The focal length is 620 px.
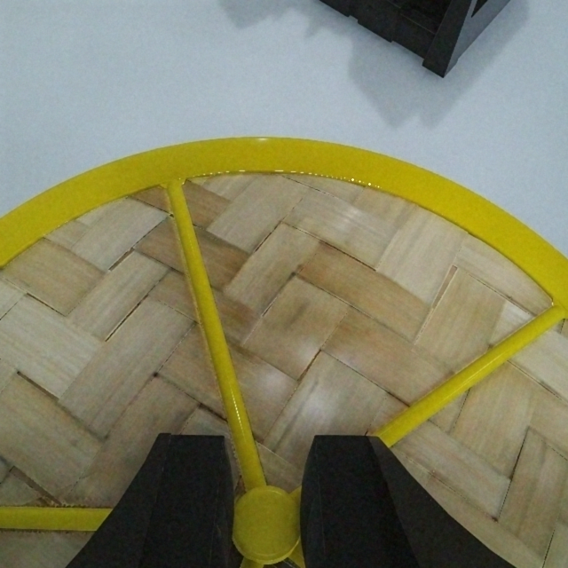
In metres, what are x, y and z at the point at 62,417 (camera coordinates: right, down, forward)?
(-0.048, 0.029, 0.133)

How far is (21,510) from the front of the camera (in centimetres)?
12.4

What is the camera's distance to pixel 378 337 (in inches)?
5.61

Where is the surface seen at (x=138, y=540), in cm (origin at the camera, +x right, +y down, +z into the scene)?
(-2.0, 3.5, 8.5)

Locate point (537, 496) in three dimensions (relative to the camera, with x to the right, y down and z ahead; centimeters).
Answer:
(5.4, 4.5, 13.2)

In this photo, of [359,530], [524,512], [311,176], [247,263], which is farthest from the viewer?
[311,176]

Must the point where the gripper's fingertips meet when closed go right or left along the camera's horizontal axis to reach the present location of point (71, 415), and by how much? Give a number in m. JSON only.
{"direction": "left", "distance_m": 0.043}

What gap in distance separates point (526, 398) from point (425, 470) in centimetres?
3.2

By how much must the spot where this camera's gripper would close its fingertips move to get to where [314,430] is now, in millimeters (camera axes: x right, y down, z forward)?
(9, -6, 13)

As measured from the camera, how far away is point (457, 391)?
13.7 centimetres

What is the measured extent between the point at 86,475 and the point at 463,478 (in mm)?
78

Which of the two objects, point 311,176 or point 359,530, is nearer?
point 359,530

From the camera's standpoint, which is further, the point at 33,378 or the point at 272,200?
the point at 272,200

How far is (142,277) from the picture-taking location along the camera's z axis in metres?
0.151

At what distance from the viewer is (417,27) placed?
1.185 ft

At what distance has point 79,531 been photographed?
0.123 m

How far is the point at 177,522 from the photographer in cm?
9.0

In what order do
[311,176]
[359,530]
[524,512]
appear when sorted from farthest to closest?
[311,176], [524,512], [359,530]

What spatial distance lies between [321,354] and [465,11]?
26.2 centimetres

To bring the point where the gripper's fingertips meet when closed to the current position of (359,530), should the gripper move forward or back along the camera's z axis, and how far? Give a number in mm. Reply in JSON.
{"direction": "back", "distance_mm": 27}

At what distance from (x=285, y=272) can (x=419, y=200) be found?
0.048 meters

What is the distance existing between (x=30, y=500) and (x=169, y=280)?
5.6 cm

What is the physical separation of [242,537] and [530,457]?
6.8 cm

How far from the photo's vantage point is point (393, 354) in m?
0.141

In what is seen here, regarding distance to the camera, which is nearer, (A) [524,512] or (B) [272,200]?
(A) [524,512]

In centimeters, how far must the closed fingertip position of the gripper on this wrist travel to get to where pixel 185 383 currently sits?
3.0

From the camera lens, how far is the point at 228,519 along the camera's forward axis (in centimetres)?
10.0
